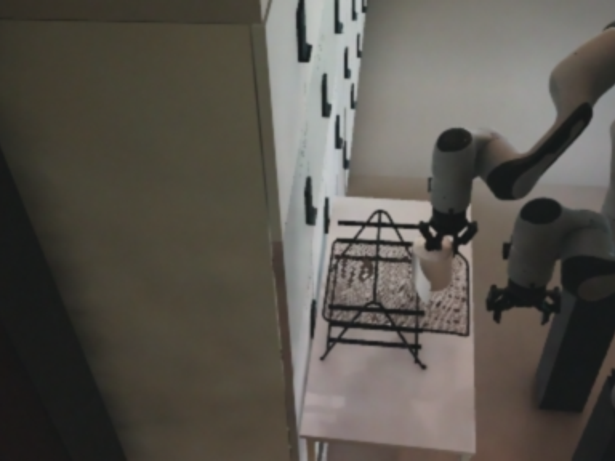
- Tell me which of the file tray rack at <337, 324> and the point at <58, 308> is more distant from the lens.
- the file tray rack at <337, 324>
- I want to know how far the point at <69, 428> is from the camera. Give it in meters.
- around 1.69 m
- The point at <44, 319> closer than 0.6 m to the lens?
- no
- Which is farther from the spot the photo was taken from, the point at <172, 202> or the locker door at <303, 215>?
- the locker door at <303, 215>
